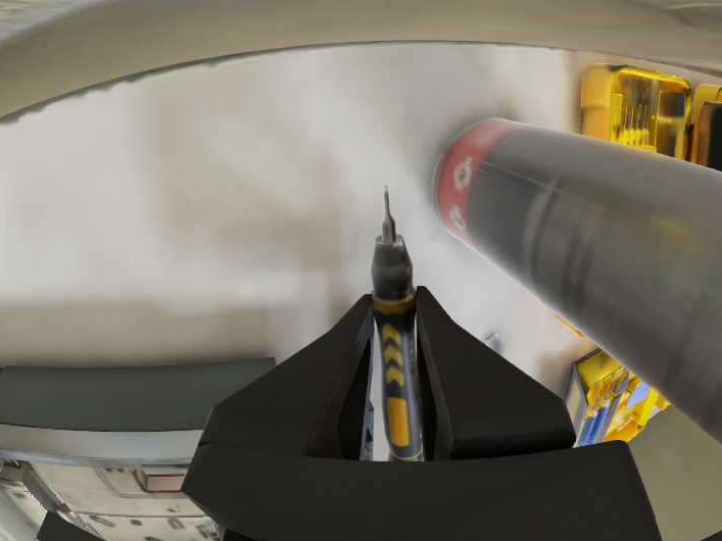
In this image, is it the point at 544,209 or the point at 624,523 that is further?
the point at 544,209

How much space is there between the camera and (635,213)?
62 millimetres

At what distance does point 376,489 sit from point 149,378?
12.2cm

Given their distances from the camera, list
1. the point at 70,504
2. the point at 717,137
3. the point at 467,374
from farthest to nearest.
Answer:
the point at 717,137, the point at 70,504, the point at 467,374

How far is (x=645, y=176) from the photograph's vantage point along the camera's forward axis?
64 millimetres

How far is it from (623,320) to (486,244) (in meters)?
0.055

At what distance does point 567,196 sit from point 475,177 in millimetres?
39

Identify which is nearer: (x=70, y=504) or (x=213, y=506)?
(x=213, y=506)

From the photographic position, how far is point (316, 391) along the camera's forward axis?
6.8 cm

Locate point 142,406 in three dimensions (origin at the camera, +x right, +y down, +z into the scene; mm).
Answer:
(-80, 51, 120)

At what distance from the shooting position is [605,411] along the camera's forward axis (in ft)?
0.782

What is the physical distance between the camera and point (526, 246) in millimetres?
92

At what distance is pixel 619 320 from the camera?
65 mm

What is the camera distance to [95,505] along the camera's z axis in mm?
117

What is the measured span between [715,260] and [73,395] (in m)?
0.194

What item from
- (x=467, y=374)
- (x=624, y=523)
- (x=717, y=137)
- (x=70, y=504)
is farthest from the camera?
(x=717, y=137)

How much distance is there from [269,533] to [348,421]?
63 mm

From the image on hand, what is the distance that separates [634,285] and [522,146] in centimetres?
5.8

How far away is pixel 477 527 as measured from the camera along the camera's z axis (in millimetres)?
43

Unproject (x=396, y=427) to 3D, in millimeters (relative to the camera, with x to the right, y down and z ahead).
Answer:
(13, 64, 147)

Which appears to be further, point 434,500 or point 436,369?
point 436,369

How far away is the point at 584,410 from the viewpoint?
0.197 m

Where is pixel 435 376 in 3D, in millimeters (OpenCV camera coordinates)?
(14, 20, 71)
